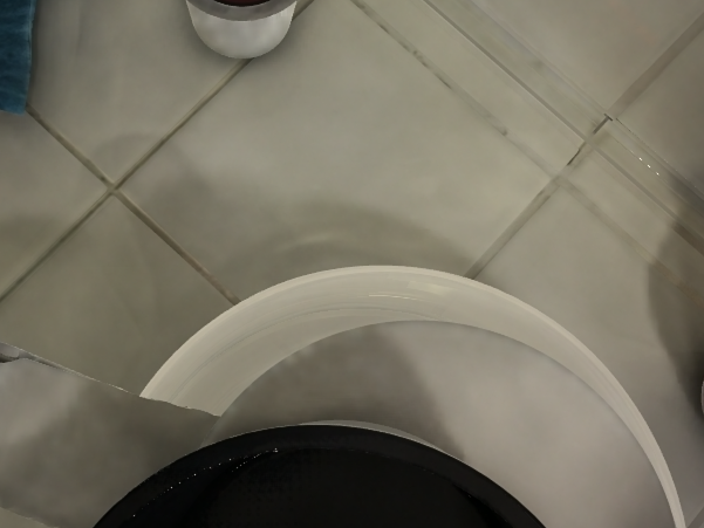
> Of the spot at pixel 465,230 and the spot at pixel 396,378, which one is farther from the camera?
the spot at pixel 465,230
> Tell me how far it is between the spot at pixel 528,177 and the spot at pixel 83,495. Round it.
9 inches
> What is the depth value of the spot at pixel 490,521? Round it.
7 inches
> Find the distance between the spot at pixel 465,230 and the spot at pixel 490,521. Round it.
7 inches
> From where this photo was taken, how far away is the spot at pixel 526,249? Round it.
14 inches
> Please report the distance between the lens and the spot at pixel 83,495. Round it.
8 inches
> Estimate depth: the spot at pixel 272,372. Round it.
8 inches
